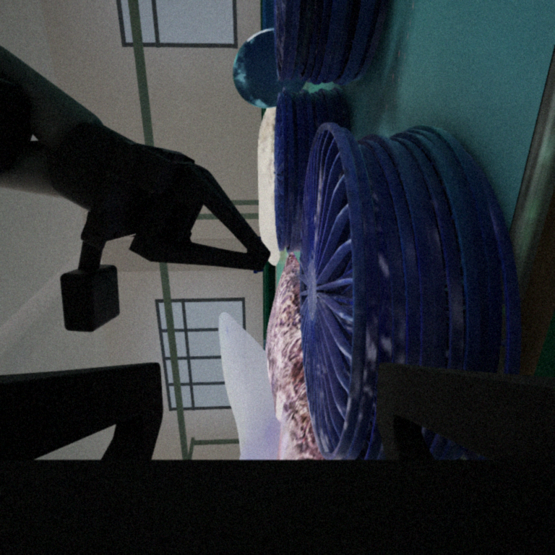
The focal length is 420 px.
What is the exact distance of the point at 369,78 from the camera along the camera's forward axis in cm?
27.1

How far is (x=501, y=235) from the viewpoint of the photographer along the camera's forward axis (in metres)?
0.123

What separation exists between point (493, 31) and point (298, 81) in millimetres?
478

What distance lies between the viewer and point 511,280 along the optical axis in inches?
4.71

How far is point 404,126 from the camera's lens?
0.210 metres

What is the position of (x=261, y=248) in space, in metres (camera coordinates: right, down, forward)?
(-0.011, -0.020, 0.284)

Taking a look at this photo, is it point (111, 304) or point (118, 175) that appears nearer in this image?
point (118, 175)

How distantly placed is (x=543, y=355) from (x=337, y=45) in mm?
1194

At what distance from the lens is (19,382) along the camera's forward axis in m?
0.049

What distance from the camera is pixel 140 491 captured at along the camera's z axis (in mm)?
21

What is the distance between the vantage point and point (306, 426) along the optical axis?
0.287 m

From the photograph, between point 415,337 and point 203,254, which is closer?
point 415,337

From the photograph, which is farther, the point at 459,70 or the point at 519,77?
the point at 459,70

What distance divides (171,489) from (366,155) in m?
0.148

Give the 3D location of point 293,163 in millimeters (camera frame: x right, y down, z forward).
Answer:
(13, -89, 329)

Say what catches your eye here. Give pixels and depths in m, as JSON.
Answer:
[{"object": "dark blue spoked disc", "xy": [326, 197], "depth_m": 0.158}]

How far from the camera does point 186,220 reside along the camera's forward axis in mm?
277

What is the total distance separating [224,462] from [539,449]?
3.6 centimetres
